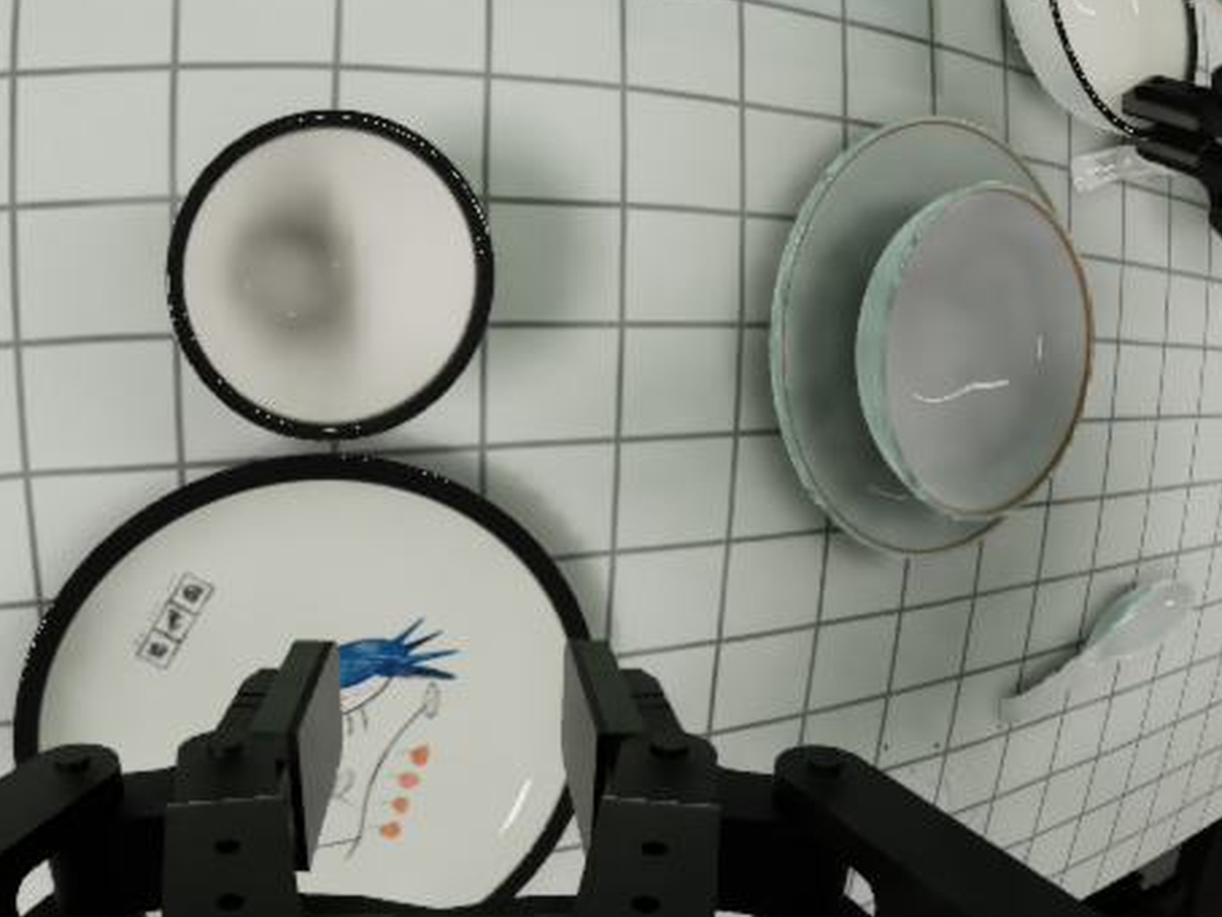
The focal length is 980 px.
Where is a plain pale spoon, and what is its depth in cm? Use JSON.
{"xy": [1142, 610], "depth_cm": 44.3}
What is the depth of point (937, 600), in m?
0.393
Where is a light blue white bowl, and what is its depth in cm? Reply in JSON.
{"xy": [958, 400], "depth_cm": 35.5}
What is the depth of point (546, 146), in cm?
29.4
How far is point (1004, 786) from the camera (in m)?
0.444
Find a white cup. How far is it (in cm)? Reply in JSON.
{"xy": [357, 314], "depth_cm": 27.1}
